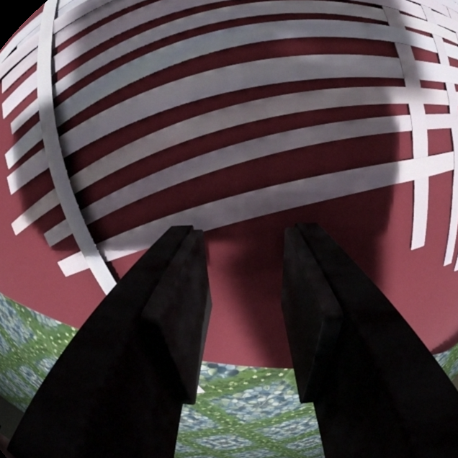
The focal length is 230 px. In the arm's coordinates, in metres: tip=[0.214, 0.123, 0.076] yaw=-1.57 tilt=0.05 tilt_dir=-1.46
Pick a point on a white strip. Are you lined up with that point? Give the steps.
White strip: at (73, 217)
Spot straight below the gripper: (242, 243)
Gap right in the picture ~ -0.068 m
Gap up in the picture ~ 0.017 m
Picture right, in the arm's axes = (cos(yaw), sin(yaw)) = (cos(-1.57), sin(-1.57)) = (0.001, -1.000)
Picture up, in the arm's axes = (-sin(yaw), cos(yaw)) = (1.000, 0.001)
Move = gap right * picture right + gap up * picture up = -0.068 * (0.001, -1.000) + 0.017 * (1.000, 0.001) = (0.017, 0.068) m
Target = tip + move = (0.214, 0.123) + (0.017, 0.068) = (0.231, 0.191) m
Length of the move = sqrt(0.017**2 + 0.068**2) = 0.070 m
Lined up (within 0.02 m)? 0.070 >= 0.02, so no
